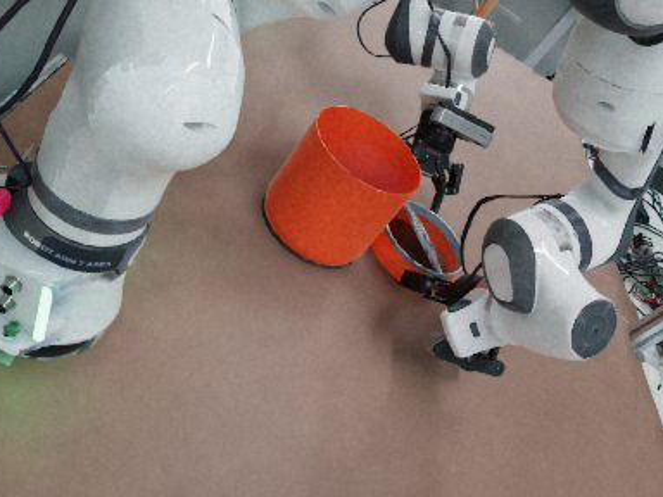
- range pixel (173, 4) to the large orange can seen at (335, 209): 510 millimeters
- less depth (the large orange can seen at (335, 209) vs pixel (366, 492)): pixel (366, 492)
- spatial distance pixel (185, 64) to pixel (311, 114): 879 millimeters
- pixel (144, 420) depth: 658 millimeters
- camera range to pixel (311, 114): 1232 millimeters
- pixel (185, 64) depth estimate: 368 millimeters
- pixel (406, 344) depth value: 954 millimeters
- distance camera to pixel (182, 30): 377 millimeters
